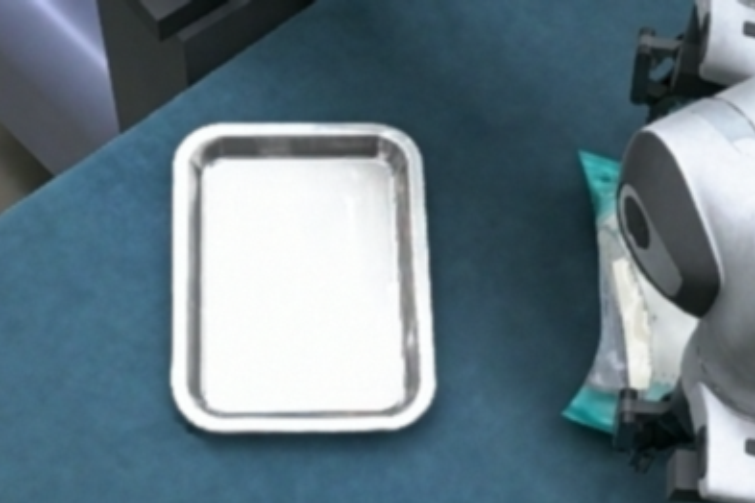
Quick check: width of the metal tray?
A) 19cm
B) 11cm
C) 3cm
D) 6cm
A

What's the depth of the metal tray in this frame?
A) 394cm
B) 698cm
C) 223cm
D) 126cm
D

